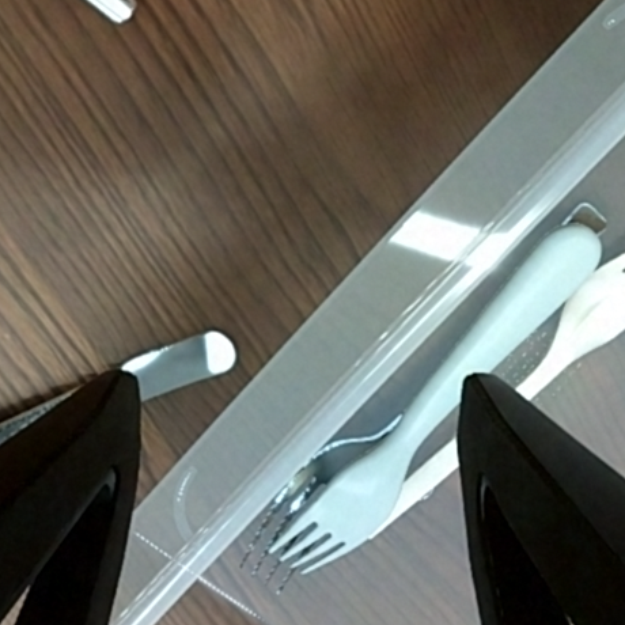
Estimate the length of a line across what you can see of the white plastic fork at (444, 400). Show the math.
Real size ≈ 15.2 cm
Opposite edges: (303, 562), (593, 231)
Size in pixels = √((593 − 303)² + (562 − 231)²) = 440 px
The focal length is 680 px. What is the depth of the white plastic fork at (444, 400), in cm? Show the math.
Distance from the camera = focal length × real size / size in pixels = 680 × 15.2 / 440 = 23.5 cm
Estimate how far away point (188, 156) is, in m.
0.226
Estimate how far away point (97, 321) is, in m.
0.238
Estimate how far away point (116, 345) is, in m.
0.241
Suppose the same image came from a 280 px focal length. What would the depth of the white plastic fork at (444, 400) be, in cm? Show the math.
Distance from the camera = focal length × real size / size in pixels = 280 × 15.2 / 440 = 9.7 cm
